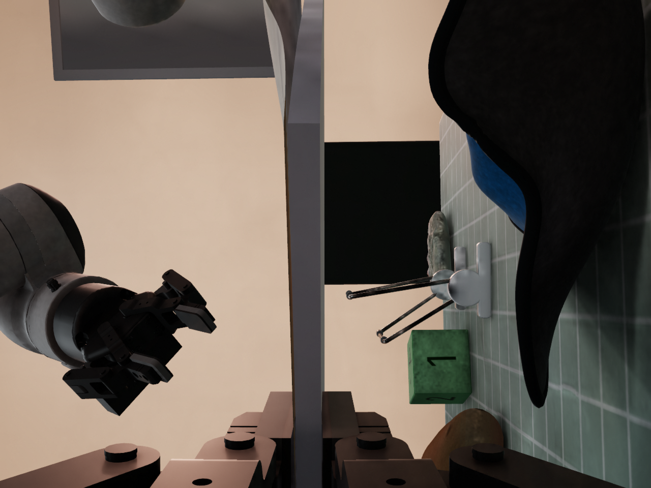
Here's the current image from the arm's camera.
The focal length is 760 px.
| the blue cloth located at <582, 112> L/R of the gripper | right |
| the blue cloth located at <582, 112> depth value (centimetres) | 33.8 |
